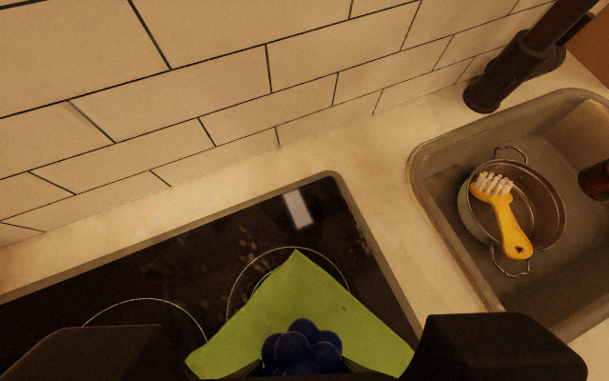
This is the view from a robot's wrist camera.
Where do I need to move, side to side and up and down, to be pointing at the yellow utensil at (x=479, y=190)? 19.4 cm to the right, 5.1 cm up
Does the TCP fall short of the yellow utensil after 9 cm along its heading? yes
